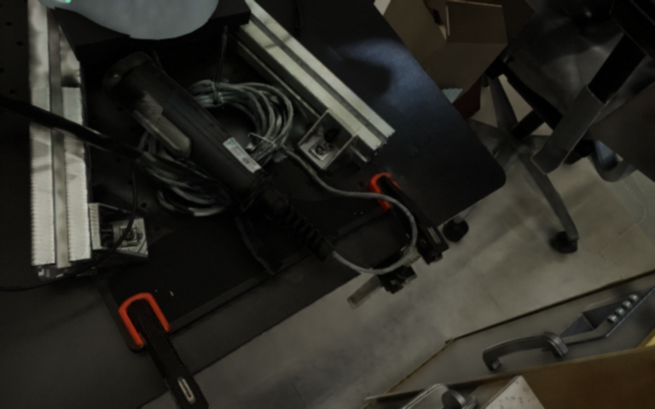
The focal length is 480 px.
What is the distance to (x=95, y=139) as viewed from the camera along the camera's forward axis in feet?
1.279

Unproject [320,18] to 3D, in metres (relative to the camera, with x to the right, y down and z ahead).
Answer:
(-0.009, -0.237, 0.609)

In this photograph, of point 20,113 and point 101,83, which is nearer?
point 20,113

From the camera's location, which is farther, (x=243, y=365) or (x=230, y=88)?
(x=243, y=365)

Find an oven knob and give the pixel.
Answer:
(448,400)

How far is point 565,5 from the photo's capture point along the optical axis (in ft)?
3.979

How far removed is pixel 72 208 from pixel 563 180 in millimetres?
1617

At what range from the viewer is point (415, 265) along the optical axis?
4.337 feet

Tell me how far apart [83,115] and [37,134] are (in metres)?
0.038

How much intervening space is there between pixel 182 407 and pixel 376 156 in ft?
1.031

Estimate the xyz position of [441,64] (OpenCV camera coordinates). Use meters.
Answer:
(0.222, -0.274, 0.938)

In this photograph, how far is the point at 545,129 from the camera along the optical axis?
171.8 cm

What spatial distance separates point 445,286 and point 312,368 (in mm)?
441

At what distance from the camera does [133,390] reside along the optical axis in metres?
0.375

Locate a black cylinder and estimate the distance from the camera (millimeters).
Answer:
(177, 132), 414 millimeters

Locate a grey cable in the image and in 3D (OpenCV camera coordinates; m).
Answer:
[252,89], at (-0.076, -0.115, 0.482)

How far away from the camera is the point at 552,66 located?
1.052 metres

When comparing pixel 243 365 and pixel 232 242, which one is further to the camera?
pixel 243 365

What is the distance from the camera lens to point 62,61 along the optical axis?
1.375 feet

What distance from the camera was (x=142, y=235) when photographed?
40.9 cm
